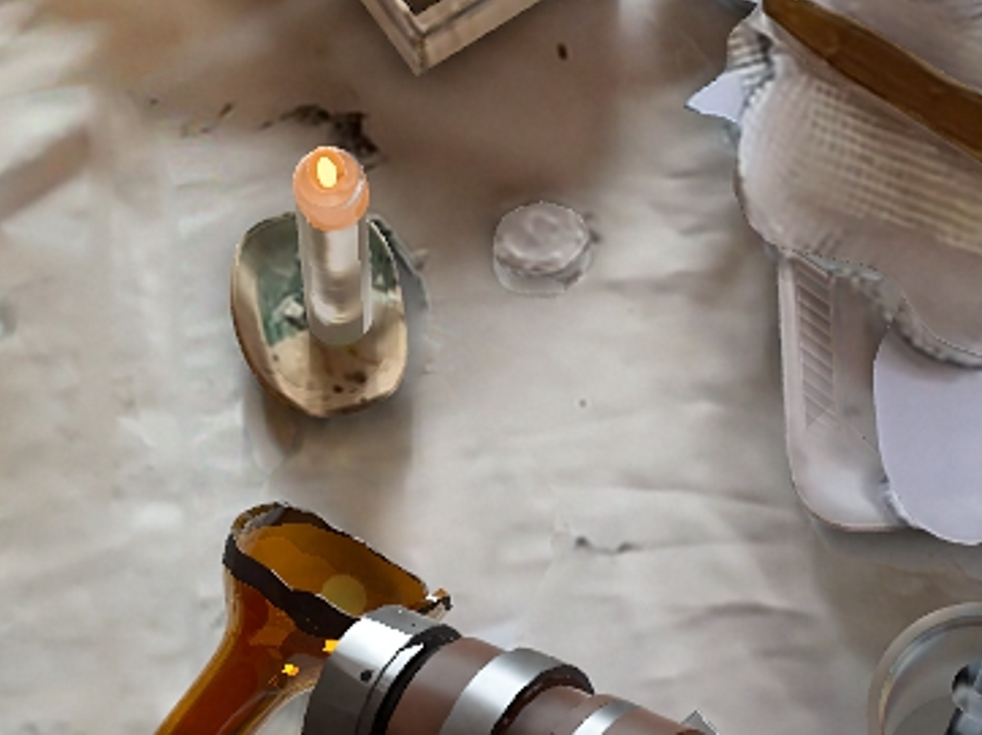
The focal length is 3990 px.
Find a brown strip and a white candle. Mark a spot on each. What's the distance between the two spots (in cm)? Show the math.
Brown strip: at (948, 104), depth ≈ 141.4 cm
White candle: at (326, 277), depth ≈ 134.5 cm
Difference across the image ≈ 22.7 cm
Depth difference = 141.4 - 134.5 = 6.9 cm
Distance = √(difference across the image² + depth difference²) = √(22.7² + 6.9²) = 23.7 cm
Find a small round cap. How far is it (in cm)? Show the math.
Location: (557, 240)
Opposite edges: (494, 240), (585, 240)
Size in the image = 585 - 494 = 91 px
Physical size ≈ 3.3 cm
Distance from the camera = focal length × physical size / size in the image = 3990 × 3.3 / 91 = 144.7 cm
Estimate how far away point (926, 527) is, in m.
1.372
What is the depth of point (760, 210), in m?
1.409
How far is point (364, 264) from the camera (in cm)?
135.0
